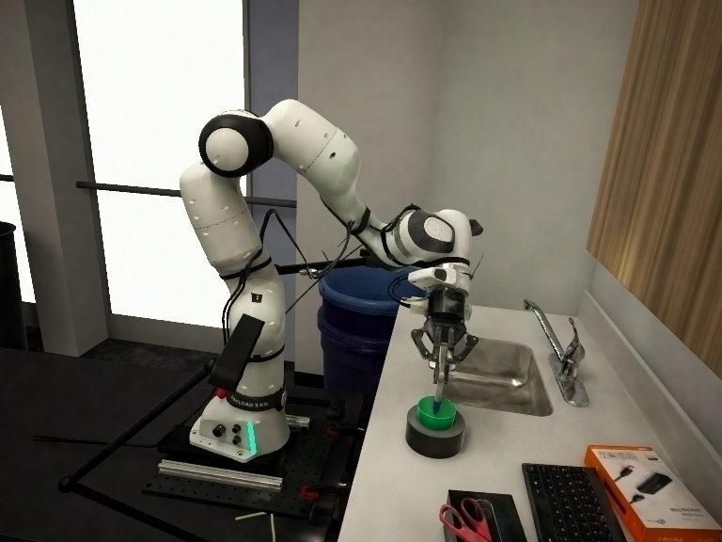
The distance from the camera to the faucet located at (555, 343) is 1263mm.
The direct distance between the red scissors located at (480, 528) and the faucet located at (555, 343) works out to 708mm.
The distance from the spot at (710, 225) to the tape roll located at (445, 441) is 701mm.
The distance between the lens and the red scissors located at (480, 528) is 672mm.
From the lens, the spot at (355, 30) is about 2036mm away.
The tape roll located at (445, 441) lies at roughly 914mm from the camera.
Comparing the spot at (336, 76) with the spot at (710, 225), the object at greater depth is the spot at (336, 76).
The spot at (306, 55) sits 2102mm from the camera.
